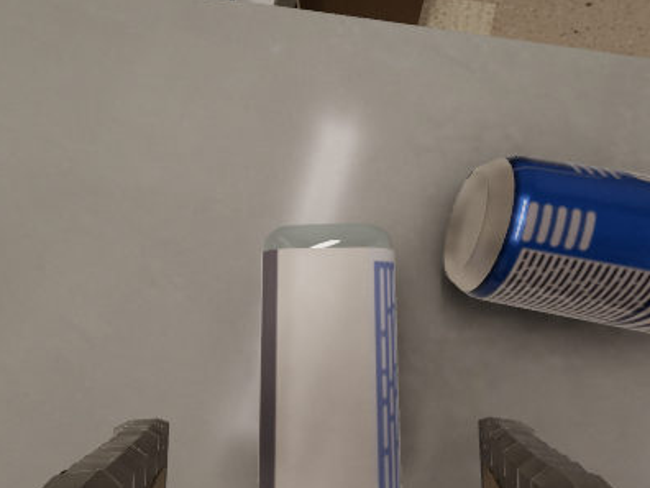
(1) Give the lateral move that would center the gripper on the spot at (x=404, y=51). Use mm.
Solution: Right: 51 mm.
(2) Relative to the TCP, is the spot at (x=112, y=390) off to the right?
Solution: No.
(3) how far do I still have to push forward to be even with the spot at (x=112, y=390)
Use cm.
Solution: 6.4 cm.
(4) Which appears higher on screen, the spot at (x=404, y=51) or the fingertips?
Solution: The spot at (x=404, y=51).
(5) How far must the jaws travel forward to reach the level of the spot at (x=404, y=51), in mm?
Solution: 51 mm.
